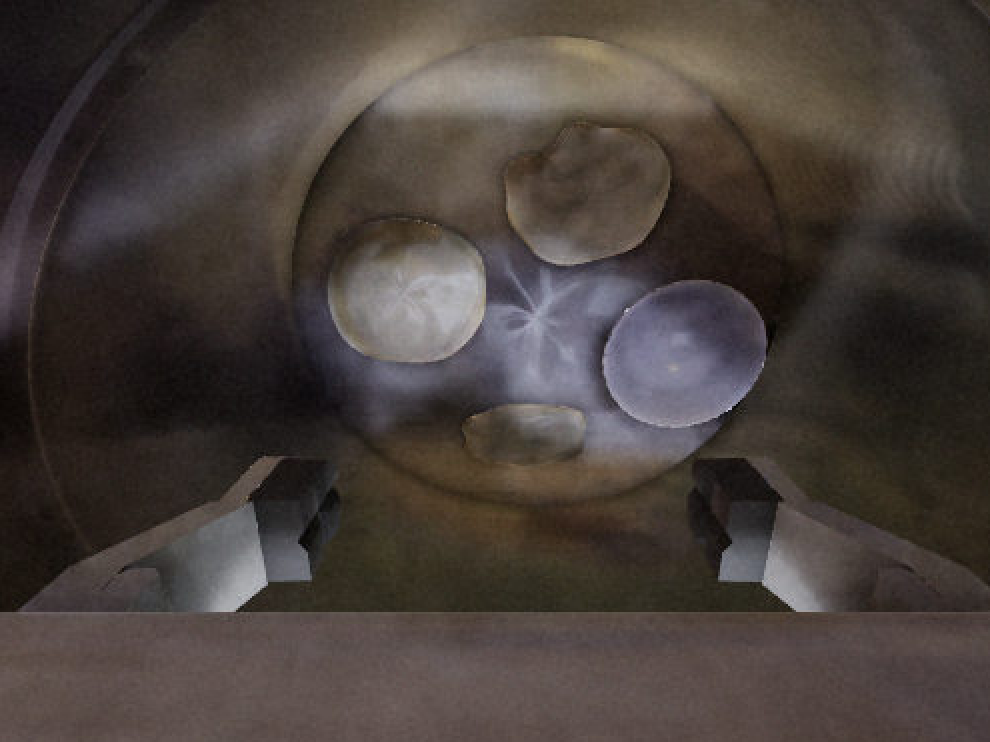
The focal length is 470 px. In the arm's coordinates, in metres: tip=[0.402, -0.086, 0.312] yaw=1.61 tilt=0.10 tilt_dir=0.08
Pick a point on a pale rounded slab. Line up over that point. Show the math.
Pale rounded slab: at (431, 267)
Going straight down, the gripper lands at: (508, 224)
Offset right in the picture ≈ -0.069 m
Offset up in the picture ≈ -0.035 m
Picture right, in the arm's axes = (cos(yaw), sin(yaw)) = (cos(1.61), sin(1.61)) = (-0.039, 0.999)
Picture up, in the arm's axes = (-sin(yaw), cos(yaw)) = (-0.999, -0.039)
Move = offset right * picture right + offset up * picture up = -0.069 * (-0.039, 0.999) + (-0.035) * (-0.999, -0.039) = (0.038, -0.068) m
New position = tip + move = (0.402, -0.086) + (0.038, -0.068) = (0.440, -0.154) m
Length of the move = sqrt(0.038^2 + (-0.068)^2) = 0.078 m
Lined up before moving (within 0.02 m)? 0.078 >= 0.02, so no
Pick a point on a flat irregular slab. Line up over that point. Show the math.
Flat irregular slab: at (585, 181)
Going straight down, the gripper lands at: (508, 224)
Offset right in the picture ≈ 0.064 m
Offset up in the picture ≈ 0.039 m
Picture right, in the arm's axes = (cos(yaw), sin(yaw)) = (cos(1.61), sin(1.61)) = (-0.039, 0.999)
Picture up, in the arm's axes = (-sin(yaw), cos(yaw)) = (-0.999, -0.039)
Move = offset right * picture right + offset up * picture up = 0.064 * (-0.039, 0.999) + 0.039 * (-0.999, -0.039) = (-0.041, 0.062) m
New position = tip + move = (0.402, -0.086) + (-0.041, 0.062) = (0.361, -0.024) m
Length of the move = sqrt((-0.041)^2 + 0.062^2) = 0.074 m
Lined up before moving (within 0.02 m)? 0.074 >= 0.02, so no
